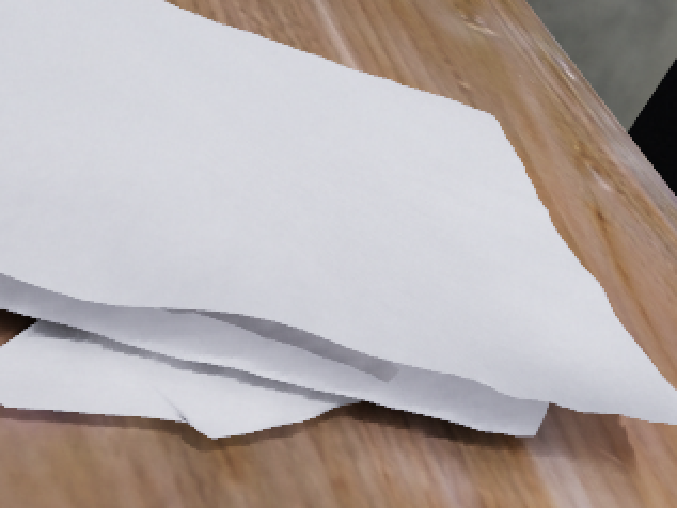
The camera's distance to the surface at (x=246, y=293) comes out to 0.20 metres.
The white towel at (x=436, y=282) has a depth from the camera of 0.24 metres.
Comparing the surface at (x=310, y=227) and the surface at (x=584, y=58), the more distant object is the surface at (x=584, y=58).
Looking through the camera, the surface at (x=532, y=417) is about 0.23 metres away.
Checking the surface at (x=1, y=75) against the surface at (x=475, y=77), the farther from the camera turns out to be the surface at (x=475, y=77).
Measured point to point, the surface at (x=475, y=77) and the white towel at (x=436, y=282) are 0.15 metres apart.
Measured in 3D, the distance from the surface at (x=532, y=417) to the surface at (x=584, y=58) is 0.94 metres.
Looking through the camera, the surface at (x=539, y=325) is about 0.24 metres away.
